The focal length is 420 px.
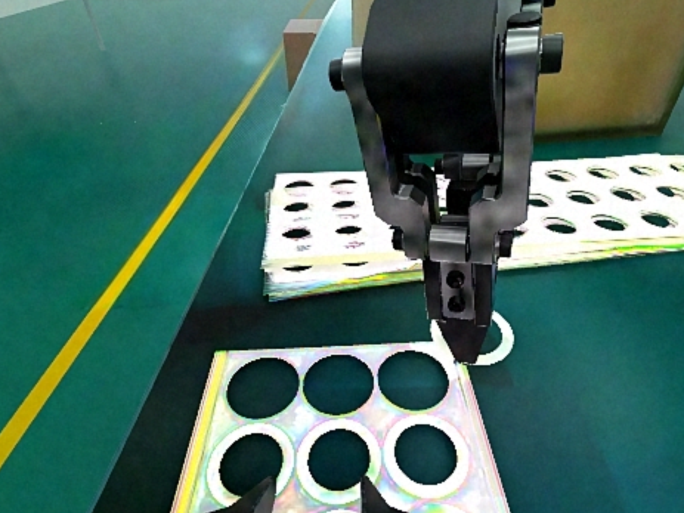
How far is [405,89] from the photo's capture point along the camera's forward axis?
0.078 metres

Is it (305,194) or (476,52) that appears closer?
(476,52)

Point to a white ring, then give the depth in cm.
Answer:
[507,340], 16.7 cm

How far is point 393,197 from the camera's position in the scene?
0.334 ft

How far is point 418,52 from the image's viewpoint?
7.4 centimetres

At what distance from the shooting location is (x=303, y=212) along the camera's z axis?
310mm

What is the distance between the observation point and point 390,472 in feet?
0.530

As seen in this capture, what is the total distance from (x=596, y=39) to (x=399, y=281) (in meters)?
0.285

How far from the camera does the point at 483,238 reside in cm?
10.0

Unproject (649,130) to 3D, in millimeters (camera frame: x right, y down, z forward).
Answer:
(305, -125, 405)

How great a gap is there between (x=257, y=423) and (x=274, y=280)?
9.0cm

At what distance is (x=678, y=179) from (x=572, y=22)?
15.3 cm

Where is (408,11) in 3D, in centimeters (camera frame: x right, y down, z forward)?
(1.2, -4.5, 7.6)

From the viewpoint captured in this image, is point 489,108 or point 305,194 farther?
point 305,194

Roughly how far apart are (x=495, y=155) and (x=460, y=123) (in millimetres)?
66

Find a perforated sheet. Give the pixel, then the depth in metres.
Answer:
(378, 269), 0.255 metres

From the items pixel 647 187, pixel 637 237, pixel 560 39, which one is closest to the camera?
pixel 560 39

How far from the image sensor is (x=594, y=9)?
33.1 cm

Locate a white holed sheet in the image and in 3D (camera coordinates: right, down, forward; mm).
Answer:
(313, 512), at (-10, 92, 152)

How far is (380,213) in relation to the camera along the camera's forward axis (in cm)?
10.7
